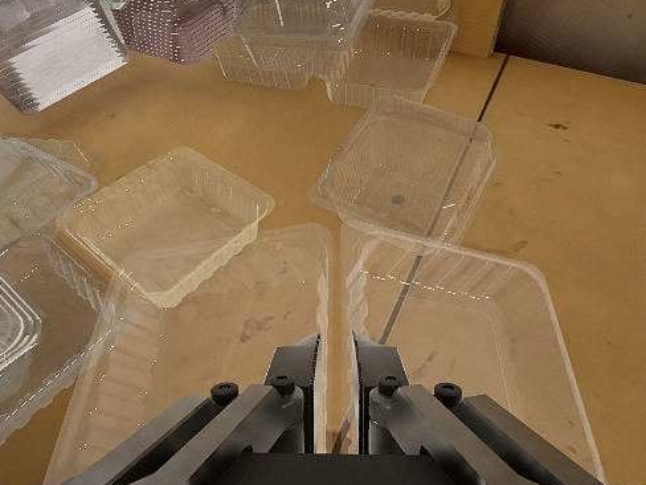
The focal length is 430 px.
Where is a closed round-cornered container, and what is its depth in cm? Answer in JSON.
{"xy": [429, 180], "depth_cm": 25.0}
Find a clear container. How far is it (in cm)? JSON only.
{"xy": [80, 162], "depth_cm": 33.5}
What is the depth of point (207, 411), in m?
0.086
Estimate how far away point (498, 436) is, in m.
0.076
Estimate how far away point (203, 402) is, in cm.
8.5
